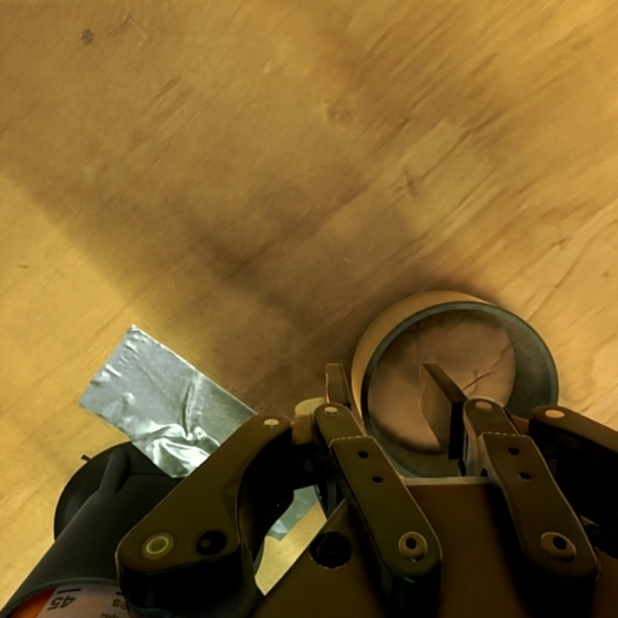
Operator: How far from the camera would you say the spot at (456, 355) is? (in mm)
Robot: roughly 188 millimetres
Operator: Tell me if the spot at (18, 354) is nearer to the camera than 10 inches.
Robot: yes
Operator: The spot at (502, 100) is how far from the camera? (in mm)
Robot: roughly 168 millimetres
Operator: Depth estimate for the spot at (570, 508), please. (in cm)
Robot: roughly 7.7 centimetres
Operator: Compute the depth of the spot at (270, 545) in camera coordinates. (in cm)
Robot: roughly 20.6 centimetres
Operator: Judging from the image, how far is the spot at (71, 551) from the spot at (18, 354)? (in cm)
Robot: roughly 9.3 centimetres
